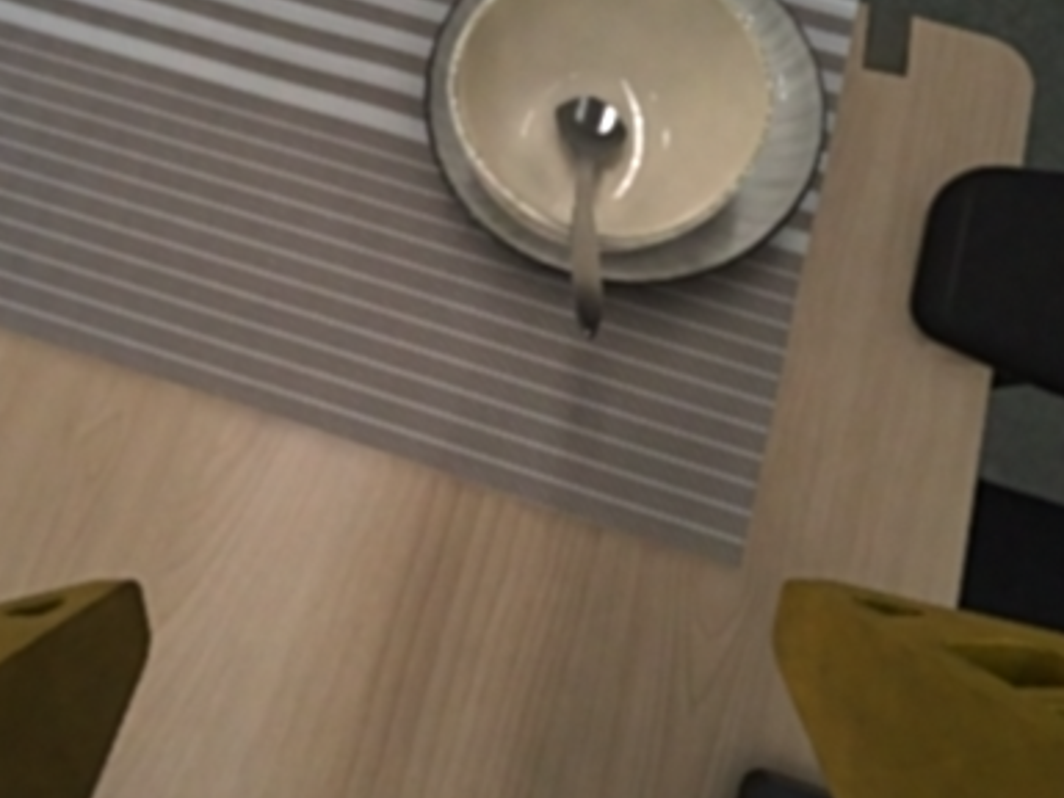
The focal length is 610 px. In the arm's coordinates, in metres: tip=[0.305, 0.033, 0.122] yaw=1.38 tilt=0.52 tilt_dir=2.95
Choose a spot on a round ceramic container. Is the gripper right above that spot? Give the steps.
Round ceramic container: at (581, 34)
Where the gripper would land: (457, 501)
Gap right in the image: about 0.055 m
Gap up in the image: about 0.203 m
Image right, in the arm's axes = (cos(yaw), sin(yaw)) = (cos(1.38), sin(1.38)) = (0.190, 0.982)
Image up, in the arm's axes = (-sin(yaw), cos(yaw)) = (-0.982, 0.190)
Move = gap right * image right + gap up * image up = 0.055 * (0.190, 0.982) + 0.203 * (-0.982, 0.190) = (-0.189, 0.093) m
Goal = tip + move = (0.305, 0.033) + (-0.189, 0.093) = (0.116, 0.126) m
Length of the move = sqrt((-0.189)^2 + 0.093^2) = 0.211 m
Lined up (within 0.02 m)? 0.211 >= 0.02, so no
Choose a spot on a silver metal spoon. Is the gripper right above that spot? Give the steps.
Silver metal spoon: at (603, 125)
Where the gripper would land: (457, 501)
Gap right in the image: about 0.067 m
Gap up in the image: about 0.168 m
Image right, in the arm's axes = (cos(yaw), sin(yaw)) = (cos(1.38), sin(1.38)) = (0.190, 0.982)
Image up, in the arm's axes = (-sin(yaw), cos(yaw)) = (-0.982, 0.190)
Move = gap right * image right + gap up * image up = 0.067 * (0.190, 0.982) + 0.168 * (-0.982, 0.190) = (-0.152, 0.098) m
Goal = tip + move = (0.305, 0.033) + (-0.152, 0.098) = (0.153, 0.131) m
Length of the move = sqrt((-0.152)^2 + 0.098^2) = 0.181 m
Lined up (within 0.02 m)? 0.181 >= 0.02, so no
